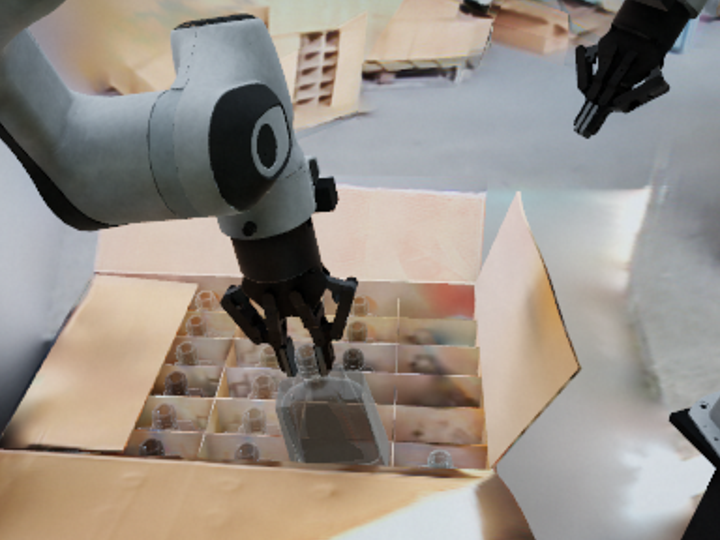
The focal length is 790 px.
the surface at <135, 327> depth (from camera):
1.041 m
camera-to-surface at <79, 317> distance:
1.053 m
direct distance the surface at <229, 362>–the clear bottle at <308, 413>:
0.255 m
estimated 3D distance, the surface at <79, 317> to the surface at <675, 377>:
1.626 m
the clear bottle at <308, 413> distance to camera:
0.800 m
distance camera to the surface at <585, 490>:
1.718 m
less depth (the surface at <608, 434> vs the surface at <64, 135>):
The surface at <64, 135>
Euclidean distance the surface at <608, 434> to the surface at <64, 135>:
1.633 m
